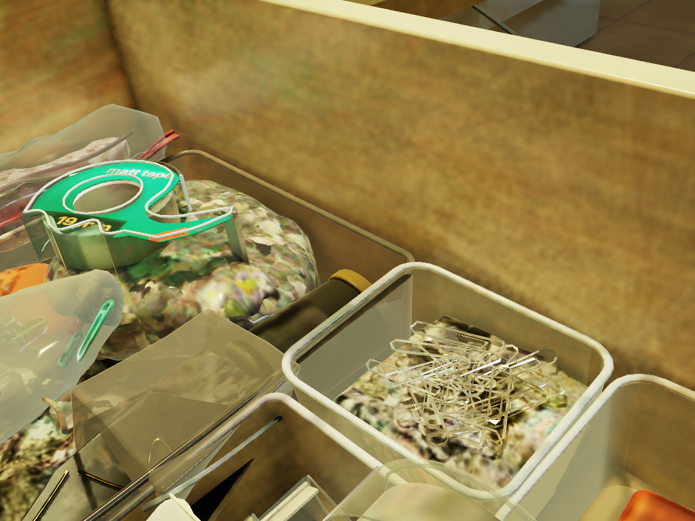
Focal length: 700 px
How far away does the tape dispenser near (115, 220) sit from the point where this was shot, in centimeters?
Around 26.2 cm
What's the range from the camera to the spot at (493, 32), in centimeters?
Around 20.0 cm
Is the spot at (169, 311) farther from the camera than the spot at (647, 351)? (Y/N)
Y
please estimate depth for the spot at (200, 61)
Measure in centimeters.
Around 30.0 cm
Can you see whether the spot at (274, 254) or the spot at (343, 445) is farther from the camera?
The spot at (274, 254)
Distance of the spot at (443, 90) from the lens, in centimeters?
Around 21.0 cm
